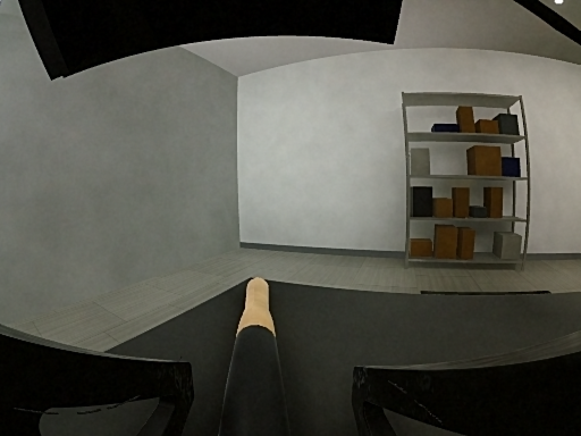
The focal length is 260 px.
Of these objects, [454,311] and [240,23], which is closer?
[240,23]

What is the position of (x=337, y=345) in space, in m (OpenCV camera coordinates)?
(0.024, 0.065, 0.123)

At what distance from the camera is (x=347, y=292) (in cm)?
19.6

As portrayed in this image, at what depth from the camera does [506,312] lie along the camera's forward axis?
0.125m

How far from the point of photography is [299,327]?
145 mm

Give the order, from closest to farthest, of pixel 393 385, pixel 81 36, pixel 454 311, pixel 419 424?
pixel 81 36 < pixel 393 385 < pixel 419 424 < pixel 454 311

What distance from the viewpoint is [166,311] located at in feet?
5.622

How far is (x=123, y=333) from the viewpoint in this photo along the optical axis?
4.370 ft

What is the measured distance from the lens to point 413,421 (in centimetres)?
6.6

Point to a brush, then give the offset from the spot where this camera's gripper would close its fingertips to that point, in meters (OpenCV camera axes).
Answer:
(261, 392), offset (-0.002, -0.002, -0.006)

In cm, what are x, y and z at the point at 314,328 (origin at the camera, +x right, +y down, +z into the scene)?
(1.4, 6.4, 14.3)

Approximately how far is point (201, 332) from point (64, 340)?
180.6 centimetres

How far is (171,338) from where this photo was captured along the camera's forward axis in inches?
4.98

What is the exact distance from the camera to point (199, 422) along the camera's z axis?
0.229ft

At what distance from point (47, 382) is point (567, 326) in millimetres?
218

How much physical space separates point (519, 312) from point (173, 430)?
19.7cm

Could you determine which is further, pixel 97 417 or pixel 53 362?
pixel 97 417
